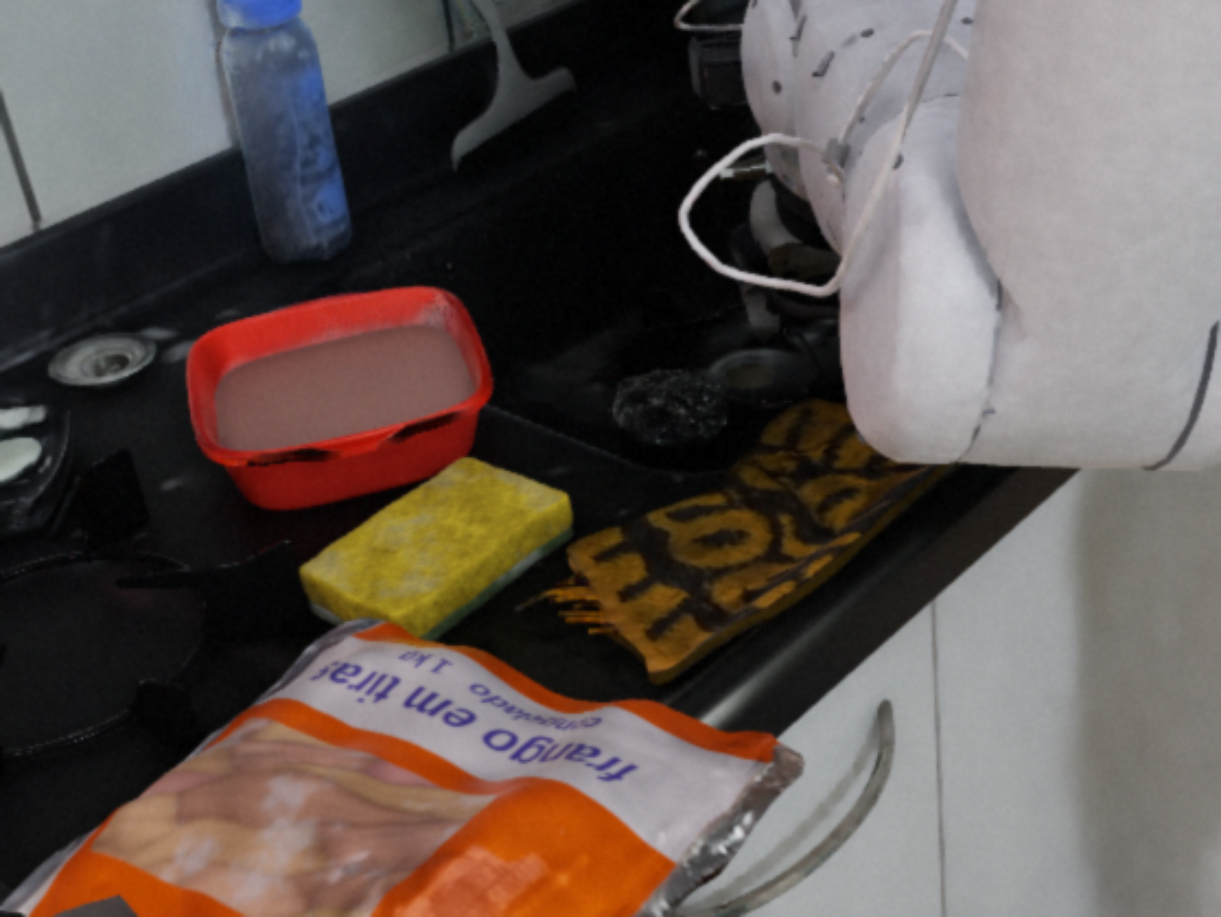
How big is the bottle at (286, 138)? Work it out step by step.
Real size ≈ 13.9 cm
Endpoints: (264, 28), (311, 262)
Apparent size = √((311 − 264)² + (262 − 28)²) = 239 px
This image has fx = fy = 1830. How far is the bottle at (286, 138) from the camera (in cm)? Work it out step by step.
Depth = focal length × real size ÷ apparent size = 1830 × 13.9 ÷ 239 = 106.4 cm
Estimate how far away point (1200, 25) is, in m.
0.39
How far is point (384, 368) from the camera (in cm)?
90.0
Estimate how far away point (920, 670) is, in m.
0.81
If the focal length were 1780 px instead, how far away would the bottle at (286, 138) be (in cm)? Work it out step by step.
Depth = focal length × real size ÷ apparent size = 1780 × 13.9 ÷ 239 = 103.5 cm
